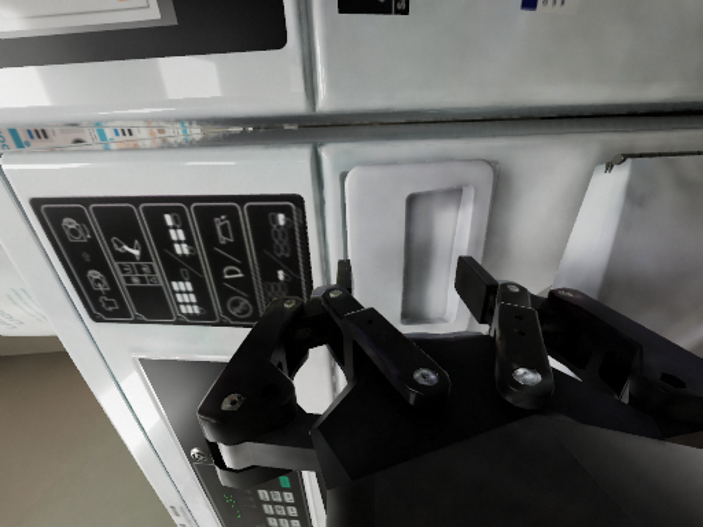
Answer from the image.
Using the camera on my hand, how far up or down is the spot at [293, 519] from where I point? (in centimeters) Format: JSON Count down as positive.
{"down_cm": 38.5}
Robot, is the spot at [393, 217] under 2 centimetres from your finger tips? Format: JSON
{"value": false}
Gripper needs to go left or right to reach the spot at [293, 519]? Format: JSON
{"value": "left"}
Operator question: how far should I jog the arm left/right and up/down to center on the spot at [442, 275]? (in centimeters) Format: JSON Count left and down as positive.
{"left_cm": -3.8, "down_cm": 2.2}
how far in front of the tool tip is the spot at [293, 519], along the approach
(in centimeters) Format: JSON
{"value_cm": 5.5}
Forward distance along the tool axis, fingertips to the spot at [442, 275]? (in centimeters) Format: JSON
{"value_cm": 3.7}
